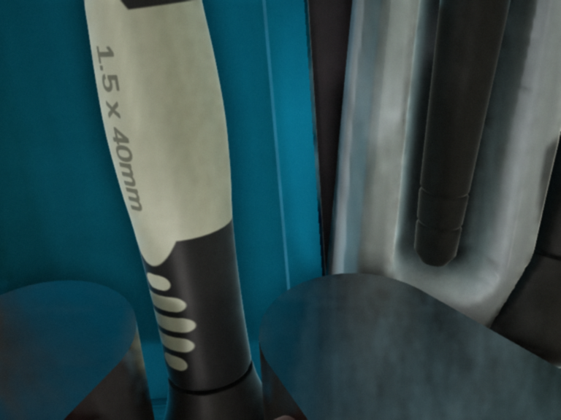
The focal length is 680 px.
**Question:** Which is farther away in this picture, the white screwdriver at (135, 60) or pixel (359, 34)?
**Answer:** pixel (359, 34)

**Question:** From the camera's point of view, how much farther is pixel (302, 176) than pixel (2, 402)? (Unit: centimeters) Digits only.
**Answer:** 3.7

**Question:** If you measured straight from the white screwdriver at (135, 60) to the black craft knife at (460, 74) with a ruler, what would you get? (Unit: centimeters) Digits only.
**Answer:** 4.0

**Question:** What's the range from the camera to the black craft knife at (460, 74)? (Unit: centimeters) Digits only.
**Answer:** 8.3

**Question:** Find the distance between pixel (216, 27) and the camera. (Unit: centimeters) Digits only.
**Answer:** 9.5

